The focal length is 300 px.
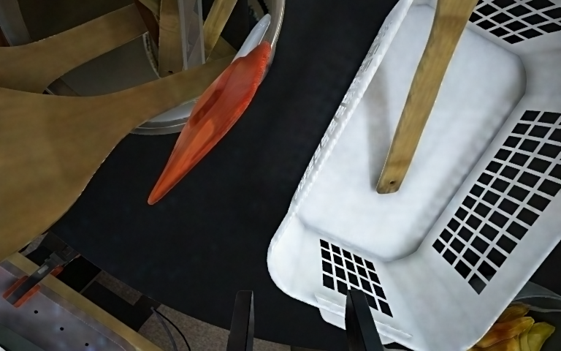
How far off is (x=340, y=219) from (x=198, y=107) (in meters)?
0.262

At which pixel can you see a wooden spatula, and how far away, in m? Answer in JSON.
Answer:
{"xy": [424, 101], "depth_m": 0.246}

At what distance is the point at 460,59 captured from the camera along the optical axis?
11.78 inches

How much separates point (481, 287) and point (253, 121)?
30.6cm

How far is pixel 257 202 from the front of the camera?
1.137 ft

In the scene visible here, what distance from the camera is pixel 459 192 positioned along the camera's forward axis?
1.091 ft

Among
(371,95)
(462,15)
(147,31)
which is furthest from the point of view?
(371,95)

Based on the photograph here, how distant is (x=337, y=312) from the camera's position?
24.9 centimetres

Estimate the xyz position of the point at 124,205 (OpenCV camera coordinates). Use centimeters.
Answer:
(-18.1, 3.4, 35.0)

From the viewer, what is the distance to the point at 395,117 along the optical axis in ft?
1.036

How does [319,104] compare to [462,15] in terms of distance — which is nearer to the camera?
[462,15]

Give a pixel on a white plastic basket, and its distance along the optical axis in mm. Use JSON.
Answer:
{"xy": [340, 180], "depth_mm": 336}

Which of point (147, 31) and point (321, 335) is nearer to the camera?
point (147, 31)

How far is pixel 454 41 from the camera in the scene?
0.693 ft

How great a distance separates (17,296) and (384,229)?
0.458 meters

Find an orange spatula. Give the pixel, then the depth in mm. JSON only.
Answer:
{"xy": [221, 110], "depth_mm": 94}

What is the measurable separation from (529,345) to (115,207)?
503 millimetres

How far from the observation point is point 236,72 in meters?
0.121

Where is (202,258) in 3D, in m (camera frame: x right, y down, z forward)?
(-0.095, 0.101, 0.368)

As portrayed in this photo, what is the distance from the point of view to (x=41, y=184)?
0.350 feet
